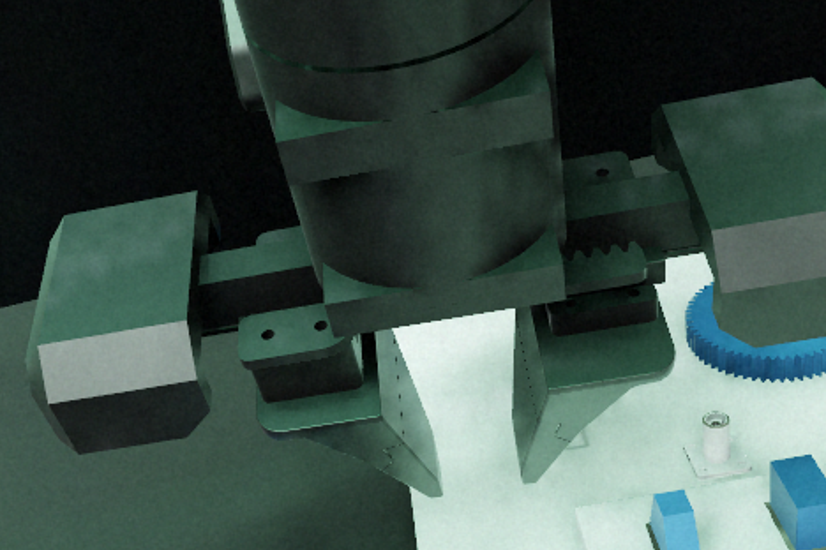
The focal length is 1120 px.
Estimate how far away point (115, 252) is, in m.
0.257
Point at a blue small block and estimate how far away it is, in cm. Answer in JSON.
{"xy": [678, 540], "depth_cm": 31.5}
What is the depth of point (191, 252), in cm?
25.2
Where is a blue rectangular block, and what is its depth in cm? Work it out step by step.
Location: (791, 480)
Edges: (797, 456), (812, 548)
Apparent span = √((812 - 797)² + (548 - 456)²) = 93 px
Physical span ≈ 2.6 cm
Depth = focal length × physical span / apparent span = 1120 × 2.6 / 93 = 31.3 cm
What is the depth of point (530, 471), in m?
0.300
